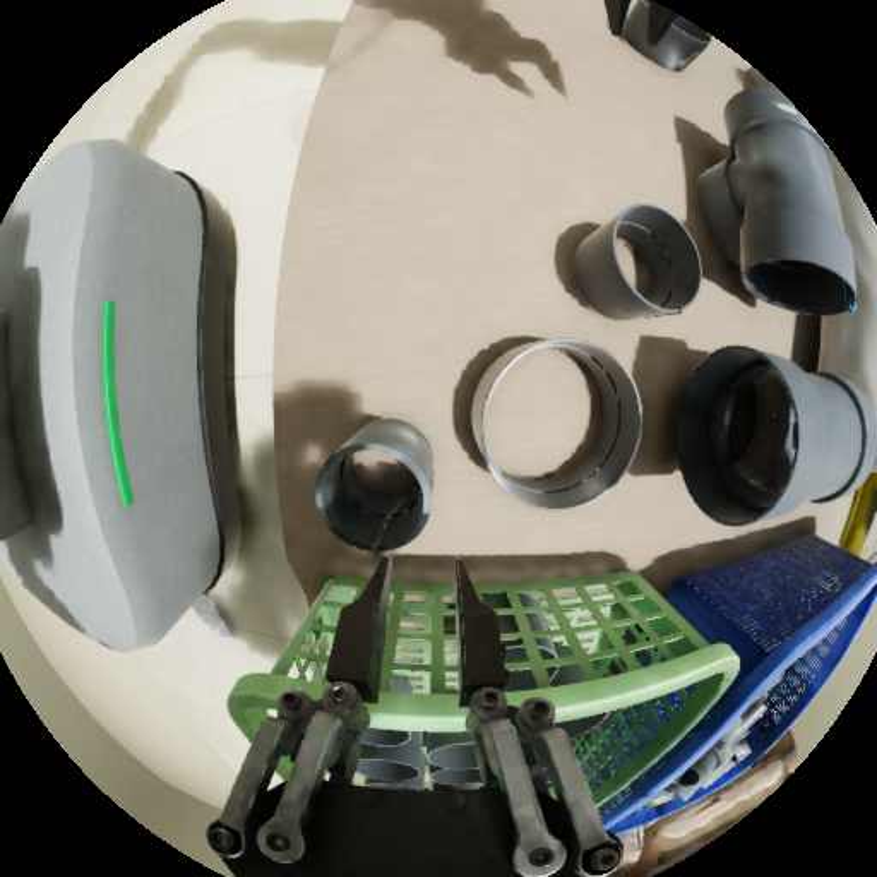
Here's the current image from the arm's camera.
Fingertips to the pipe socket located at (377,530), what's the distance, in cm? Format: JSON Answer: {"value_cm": 6.0}
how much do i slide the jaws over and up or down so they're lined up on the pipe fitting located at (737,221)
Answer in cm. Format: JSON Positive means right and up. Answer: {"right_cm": 24.8, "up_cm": 19.6}
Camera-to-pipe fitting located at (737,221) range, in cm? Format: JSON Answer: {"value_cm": 15.2}
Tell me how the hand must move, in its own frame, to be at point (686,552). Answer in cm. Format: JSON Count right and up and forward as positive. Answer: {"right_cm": 25.4, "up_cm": -11.1, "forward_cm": 8.7}
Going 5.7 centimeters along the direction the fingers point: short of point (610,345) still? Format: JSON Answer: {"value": true}
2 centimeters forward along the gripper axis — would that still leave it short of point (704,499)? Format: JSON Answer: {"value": true}
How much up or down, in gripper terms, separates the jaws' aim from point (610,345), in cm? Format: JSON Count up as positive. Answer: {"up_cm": 7.2}
